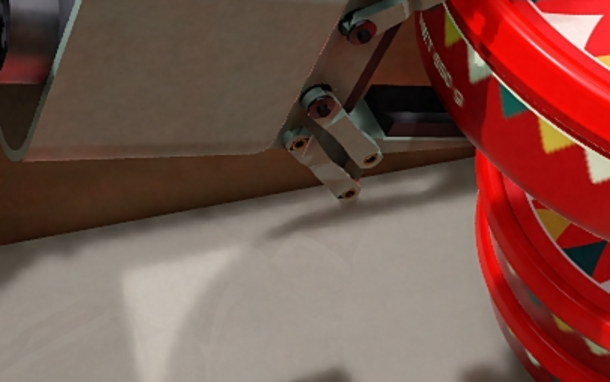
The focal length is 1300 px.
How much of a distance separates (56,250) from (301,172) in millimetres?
160

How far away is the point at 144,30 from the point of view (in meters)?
0.391

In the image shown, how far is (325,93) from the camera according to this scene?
18.00 inches

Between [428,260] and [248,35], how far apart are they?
400 millimetres

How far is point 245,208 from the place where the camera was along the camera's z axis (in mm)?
816

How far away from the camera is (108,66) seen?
0.397 m

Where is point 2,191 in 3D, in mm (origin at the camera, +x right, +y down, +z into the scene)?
(-179, 0, 764)

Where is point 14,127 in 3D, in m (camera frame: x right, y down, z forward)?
(-0.094, -0.021, 0.420)

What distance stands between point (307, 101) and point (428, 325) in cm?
33.4

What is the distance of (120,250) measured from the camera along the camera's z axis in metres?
0.803

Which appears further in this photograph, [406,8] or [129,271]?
[129,271]

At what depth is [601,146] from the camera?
45.0 cm

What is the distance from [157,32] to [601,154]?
0.165 m

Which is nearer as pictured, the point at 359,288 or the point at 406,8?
the point at 406,8

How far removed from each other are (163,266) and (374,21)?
0.388m

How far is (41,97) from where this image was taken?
1.311 ft

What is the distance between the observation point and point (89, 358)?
0.763 metres

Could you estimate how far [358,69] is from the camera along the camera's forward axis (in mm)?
461

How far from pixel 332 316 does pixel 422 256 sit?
0.068 m

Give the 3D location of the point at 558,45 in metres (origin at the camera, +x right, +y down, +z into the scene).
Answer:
(0.088, -0.051, 0.457)
